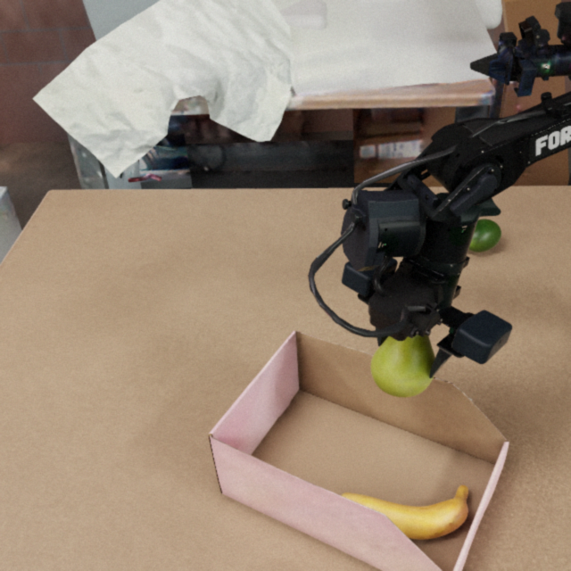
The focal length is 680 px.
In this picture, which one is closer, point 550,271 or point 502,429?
point 502,429

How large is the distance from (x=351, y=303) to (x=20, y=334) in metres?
0.560

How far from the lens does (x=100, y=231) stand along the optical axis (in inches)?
54.35

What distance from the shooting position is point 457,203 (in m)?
0.619

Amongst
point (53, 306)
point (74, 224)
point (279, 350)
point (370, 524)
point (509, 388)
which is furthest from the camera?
point (74, 224)

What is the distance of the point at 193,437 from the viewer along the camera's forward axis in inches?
37.40

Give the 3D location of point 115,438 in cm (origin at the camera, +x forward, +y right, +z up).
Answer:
(95.6, -23.8, -21.4)

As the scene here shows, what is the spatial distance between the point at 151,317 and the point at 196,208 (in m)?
0.349

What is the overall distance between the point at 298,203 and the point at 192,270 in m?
0.296

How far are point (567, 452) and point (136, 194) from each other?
100.4 cm

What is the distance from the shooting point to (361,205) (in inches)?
25.07

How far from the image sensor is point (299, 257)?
1.273 meters

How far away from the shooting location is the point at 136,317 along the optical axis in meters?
1.162

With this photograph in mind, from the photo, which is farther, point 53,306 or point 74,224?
point 74,224

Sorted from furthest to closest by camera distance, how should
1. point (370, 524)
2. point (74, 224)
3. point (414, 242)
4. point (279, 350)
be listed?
1. point (74, 224)
2. point (279, 350)
3. point (370, 524)
4. point (414, 242)

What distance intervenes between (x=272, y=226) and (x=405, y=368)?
2.151 ft

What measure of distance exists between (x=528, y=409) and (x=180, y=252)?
68.6 cm

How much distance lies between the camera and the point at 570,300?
1.136 metres

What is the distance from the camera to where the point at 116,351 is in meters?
1.098

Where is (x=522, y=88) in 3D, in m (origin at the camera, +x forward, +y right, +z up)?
(1.278, 0.444, 0.369)

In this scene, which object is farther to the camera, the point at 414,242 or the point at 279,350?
the point at 279,350

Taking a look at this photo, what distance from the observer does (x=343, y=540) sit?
78.5cm

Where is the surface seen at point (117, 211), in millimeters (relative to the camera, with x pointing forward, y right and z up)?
(1440, -355, 157)
